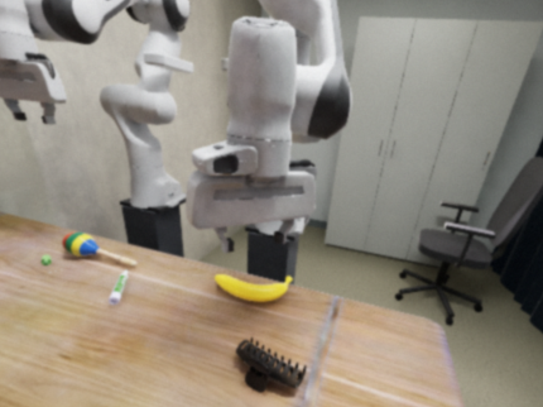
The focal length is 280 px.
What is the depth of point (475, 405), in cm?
138.5
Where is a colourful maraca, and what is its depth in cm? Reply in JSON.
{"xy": [82, 243], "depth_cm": 65.4}
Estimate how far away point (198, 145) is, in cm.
211.1
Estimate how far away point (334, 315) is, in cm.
57.0
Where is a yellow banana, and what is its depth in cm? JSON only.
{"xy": [278, 290], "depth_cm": 58.4}
